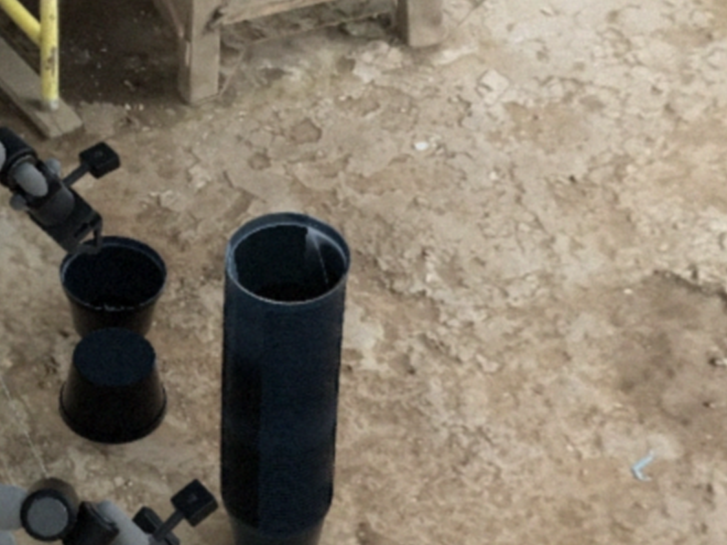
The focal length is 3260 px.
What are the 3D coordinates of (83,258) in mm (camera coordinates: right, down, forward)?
(-385, -19, 4480)

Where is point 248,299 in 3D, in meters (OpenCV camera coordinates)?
(-0.134, 0.031, 3.788)

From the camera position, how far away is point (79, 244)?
14.535ft

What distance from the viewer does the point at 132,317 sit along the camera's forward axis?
4.41m

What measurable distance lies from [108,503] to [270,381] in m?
0.25

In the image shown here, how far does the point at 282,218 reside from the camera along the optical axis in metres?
3.88

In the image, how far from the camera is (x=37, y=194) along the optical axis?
14.029 feet

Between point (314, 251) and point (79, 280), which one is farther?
point (79, 280)

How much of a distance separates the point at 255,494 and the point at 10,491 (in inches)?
15.59

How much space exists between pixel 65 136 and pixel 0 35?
23.3cm

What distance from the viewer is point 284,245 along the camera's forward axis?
12.785 feet

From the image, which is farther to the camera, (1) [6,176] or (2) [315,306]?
(1) [6,176]

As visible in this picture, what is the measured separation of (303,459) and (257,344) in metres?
0.22

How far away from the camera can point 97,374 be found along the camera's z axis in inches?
168.87

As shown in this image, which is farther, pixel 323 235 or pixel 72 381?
pixel 72 381

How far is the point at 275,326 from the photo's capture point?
3.81 metres

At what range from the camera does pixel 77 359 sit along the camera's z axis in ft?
14.13
